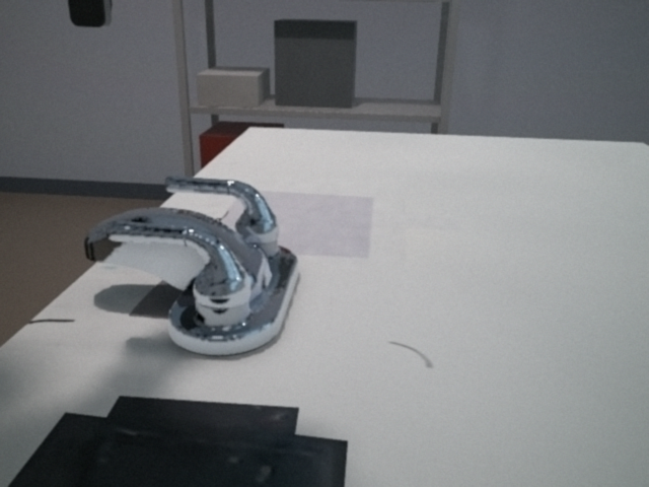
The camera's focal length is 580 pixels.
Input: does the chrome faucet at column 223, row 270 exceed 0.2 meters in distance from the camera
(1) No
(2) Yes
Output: 2
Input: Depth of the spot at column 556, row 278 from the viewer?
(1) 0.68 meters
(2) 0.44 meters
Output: 2
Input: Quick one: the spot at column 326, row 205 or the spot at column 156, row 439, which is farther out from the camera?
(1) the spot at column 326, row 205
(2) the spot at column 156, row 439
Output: 1
